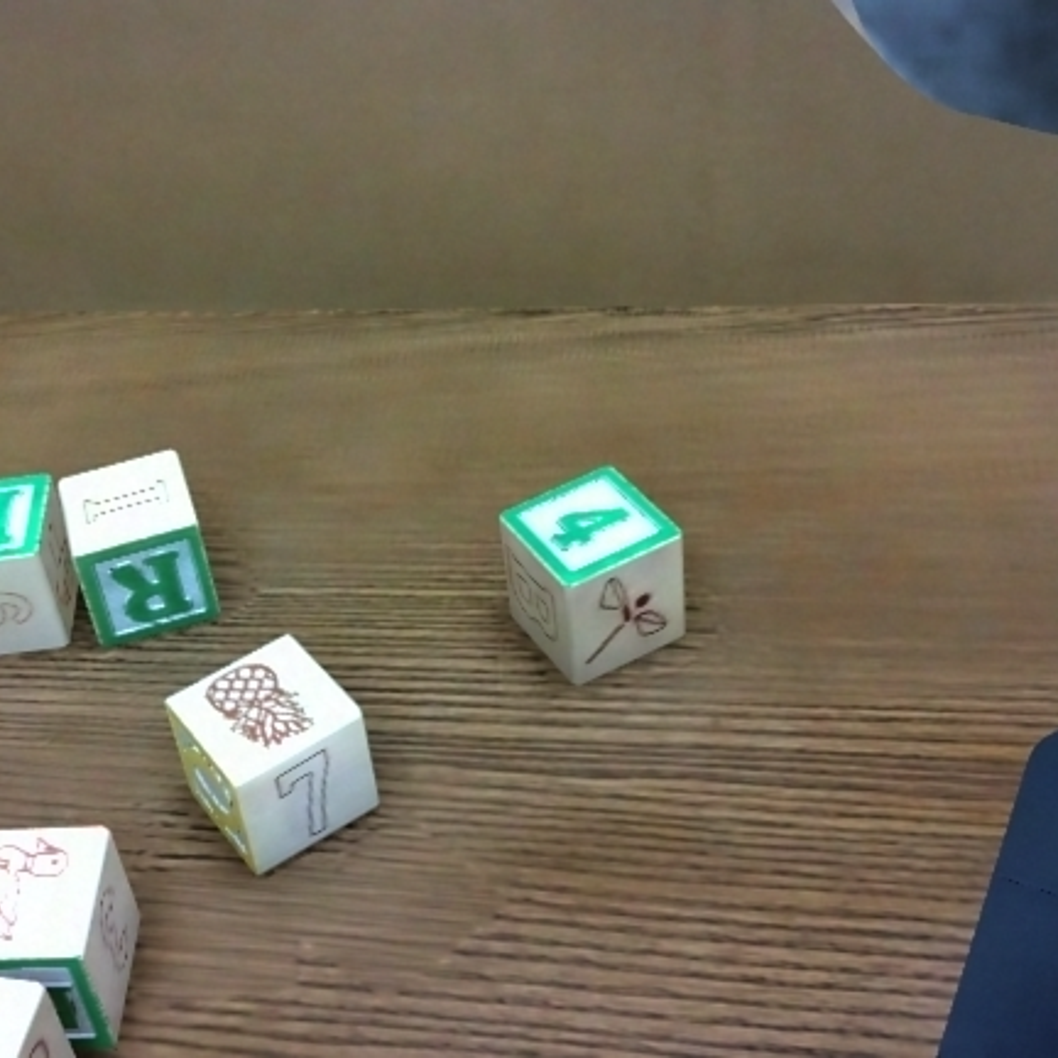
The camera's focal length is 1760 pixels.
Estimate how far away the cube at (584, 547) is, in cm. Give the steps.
Physical span: about 4.2 cm
Edges: (556, 487), (636, 658)
Span in pixels = sqrt((636 - 556)^2 + (658 - 487)^2) = 189 px
Depth = focal length * physical span / span in pixels = 1760 * 4.2 / 189 = 39.1 cm
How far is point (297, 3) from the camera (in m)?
0.471
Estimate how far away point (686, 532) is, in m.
0.420
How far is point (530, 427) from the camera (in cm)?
46.0
